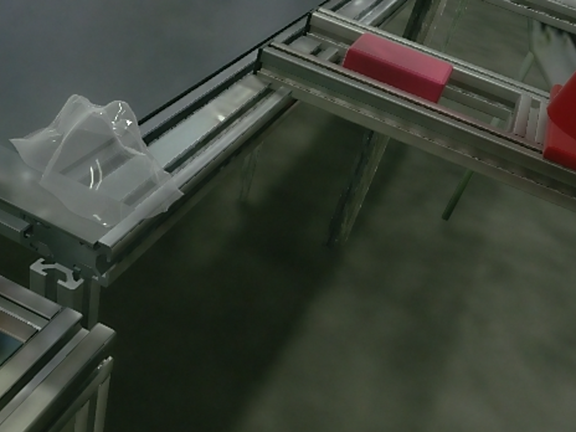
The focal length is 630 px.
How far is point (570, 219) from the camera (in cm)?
214.2
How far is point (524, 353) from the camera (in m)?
1.569
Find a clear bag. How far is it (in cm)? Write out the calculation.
Location: (77, 159)
Opposite edges: (56, 197), (141, 137)
Apparent size = √((141 - 56)² + (197 - 137)²) = 104 px
True size ≈ 5.9 cm
Depth = focal length × true size / apparent size = 630 × 5.9 / 104 = 35.7 cm
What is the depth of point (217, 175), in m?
0.452
